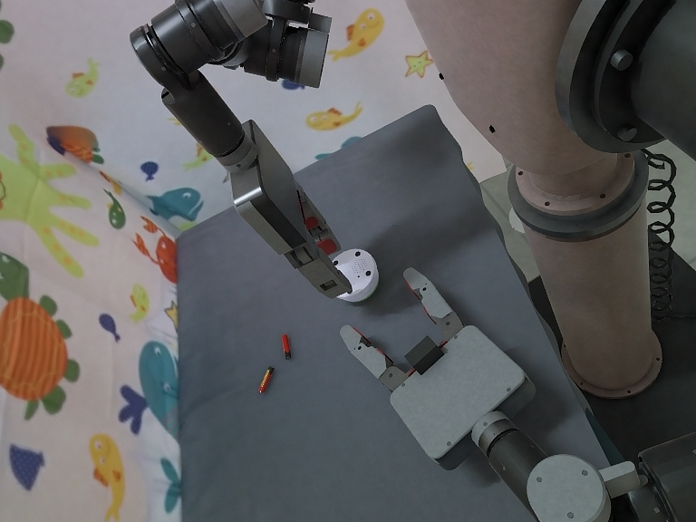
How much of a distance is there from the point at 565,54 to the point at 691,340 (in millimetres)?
1011

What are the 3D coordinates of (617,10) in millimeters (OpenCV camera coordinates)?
(148, -138, 306)

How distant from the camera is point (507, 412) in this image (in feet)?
2.079

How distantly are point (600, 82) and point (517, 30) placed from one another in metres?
0.067

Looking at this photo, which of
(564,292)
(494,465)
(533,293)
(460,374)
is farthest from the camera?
(533,293)

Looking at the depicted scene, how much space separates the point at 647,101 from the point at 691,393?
0.961 m

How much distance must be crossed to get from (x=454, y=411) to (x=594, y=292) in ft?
0.988

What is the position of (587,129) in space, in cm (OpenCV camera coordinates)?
(15.8, -8.7, 36.7)

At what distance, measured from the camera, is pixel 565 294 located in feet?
2.715

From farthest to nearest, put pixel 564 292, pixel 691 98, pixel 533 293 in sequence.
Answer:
pixel 533 293
pixel 564 292
pixel 691 98

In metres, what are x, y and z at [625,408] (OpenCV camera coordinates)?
(0.554, 0.294, 1.112)

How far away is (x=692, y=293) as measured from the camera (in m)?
1.163

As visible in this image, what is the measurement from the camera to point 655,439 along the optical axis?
1.063 metres

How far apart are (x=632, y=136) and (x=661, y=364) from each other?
92.0 cm

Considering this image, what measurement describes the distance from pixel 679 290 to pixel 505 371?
2.469 ft

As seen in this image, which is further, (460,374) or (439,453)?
(460,374)

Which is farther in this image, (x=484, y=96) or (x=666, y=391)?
(x=666, y=391)

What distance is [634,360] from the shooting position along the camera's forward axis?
1021 millimetres

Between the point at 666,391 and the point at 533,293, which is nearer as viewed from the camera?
the point at 666,391

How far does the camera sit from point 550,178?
638 millimetres

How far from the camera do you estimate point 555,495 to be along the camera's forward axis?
440mm

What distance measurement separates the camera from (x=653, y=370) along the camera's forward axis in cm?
111.3

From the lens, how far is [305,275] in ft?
2.486
